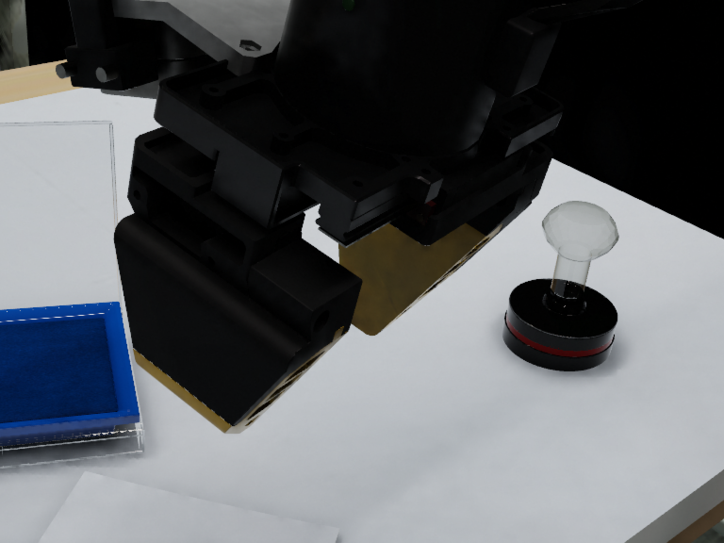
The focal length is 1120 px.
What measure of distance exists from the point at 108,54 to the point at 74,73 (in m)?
0.016

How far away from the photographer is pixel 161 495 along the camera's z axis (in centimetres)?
42.5

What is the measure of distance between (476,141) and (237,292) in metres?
0.073

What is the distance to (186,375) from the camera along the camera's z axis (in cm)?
28.8

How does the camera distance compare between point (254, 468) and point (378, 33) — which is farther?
point (254, 468)

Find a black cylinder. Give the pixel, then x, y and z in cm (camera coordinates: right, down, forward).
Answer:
[587, 361], at (10.5, 4.2, 51.9)

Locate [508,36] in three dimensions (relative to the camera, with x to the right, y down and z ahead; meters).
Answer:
(0.034, -0.055, 0.260)

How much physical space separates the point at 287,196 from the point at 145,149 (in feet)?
0.124

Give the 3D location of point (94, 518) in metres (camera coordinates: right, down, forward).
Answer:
(-0.098, 0.091, 0.412)

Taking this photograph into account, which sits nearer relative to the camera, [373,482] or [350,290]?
[350,290]

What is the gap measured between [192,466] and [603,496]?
0.541ft

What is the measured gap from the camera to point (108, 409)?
0.447 metres

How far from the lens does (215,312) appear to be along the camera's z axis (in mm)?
271

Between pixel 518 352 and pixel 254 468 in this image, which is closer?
pixel 254 468

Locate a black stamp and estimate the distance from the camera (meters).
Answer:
(538,308), 0.527 meters

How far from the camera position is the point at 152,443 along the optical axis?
455 millimetres

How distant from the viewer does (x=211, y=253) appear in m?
0.271

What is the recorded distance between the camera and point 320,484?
1.449 ft

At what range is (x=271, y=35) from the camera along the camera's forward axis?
0.294 m
